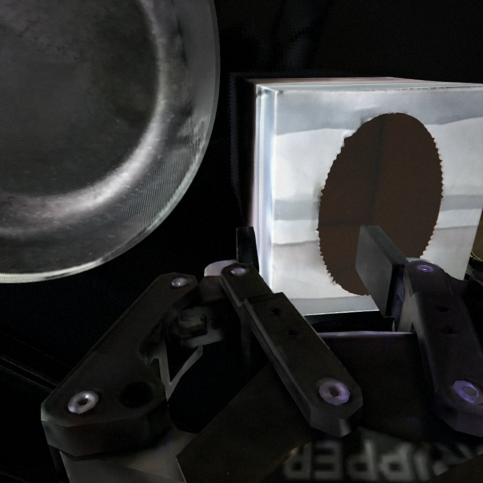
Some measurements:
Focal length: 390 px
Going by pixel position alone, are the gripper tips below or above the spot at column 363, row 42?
In the frame, the gripper tips are below the spot at column 363, row 42.
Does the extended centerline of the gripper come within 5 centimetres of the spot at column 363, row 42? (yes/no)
No.
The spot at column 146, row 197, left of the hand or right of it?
Easy: left.
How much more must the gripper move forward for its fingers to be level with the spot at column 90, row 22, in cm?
The spot at column 90, row 22: 13.0 centimetres.
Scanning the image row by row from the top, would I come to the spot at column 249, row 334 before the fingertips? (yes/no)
No.
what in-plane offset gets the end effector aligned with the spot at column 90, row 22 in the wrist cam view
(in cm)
That's 11.9 centimetres left and 9.4 centimetres up.
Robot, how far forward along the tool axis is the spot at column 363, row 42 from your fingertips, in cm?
Around 16.1 centimetres to go.
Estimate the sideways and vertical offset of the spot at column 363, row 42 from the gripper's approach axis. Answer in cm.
You'd move 6.5 centimetres right and 8.3 centimetres up.
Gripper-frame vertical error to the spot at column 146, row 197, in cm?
Shift 1.3 centimetres down.
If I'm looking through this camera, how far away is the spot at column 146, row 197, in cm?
About 26.9 centimetres.
